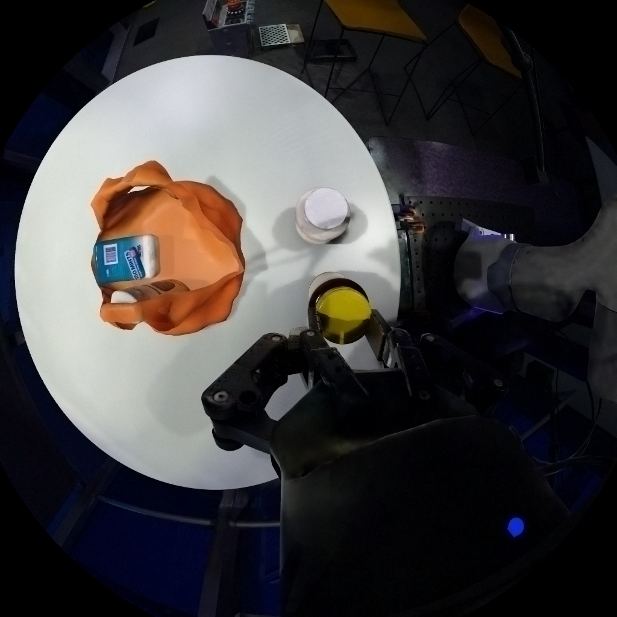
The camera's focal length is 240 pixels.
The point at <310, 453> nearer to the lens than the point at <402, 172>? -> yes
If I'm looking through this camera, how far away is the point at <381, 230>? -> approx. 30 centimetres
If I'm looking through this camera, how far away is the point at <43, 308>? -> approx. 29 centimetres
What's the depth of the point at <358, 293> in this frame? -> approx. 16 centimetres
